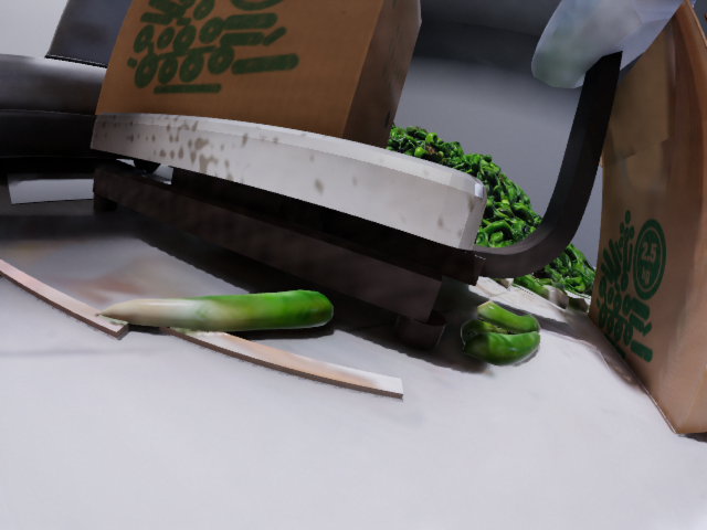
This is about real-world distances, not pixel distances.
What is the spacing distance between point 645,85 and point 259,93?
1.141 ft

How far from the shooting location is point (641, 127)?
193 millimetres

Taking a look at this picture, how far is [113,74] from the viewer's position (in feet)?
0.682

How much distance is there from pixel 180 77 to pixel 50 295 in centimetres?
19.5

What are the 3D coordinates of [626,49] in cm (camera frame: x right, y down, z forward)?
(27.2, -21.5, 16.4)

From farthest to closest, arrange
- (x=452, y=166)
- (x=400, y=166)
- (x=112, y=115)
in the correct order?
(x=452, y=166), (x=112, y=115), (x=400, y=166)

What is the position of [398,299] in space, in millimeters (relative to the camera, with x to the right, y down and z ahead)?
(24, 18, 161)

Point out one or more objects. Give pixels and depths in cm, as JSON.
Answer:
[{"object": "digital scale", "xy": [345, 226], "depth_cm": 28.2}, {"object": "green pepper", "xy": [235, 309], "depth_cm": 12.5}, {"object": "cardboard offcut", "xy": [71, 305], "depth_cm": 9.4}]

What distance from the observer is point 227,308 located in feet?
0.405

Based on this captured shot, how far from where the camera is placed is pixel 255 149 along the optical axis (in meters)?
0.152

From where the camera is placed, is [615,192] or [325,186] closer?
[325,186]

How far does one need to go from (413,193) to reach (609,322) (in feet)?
1.093

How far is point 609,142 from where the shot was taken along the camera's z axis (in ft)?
0.937

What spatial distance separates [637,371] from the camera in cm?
18.7

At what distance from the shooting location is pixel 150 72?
0.198 m

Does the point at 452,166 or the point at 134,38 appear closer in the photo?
the point at 134,38

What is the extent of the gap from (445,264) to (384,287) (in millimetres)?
121

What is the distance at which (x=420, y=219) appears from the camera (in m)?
0.137
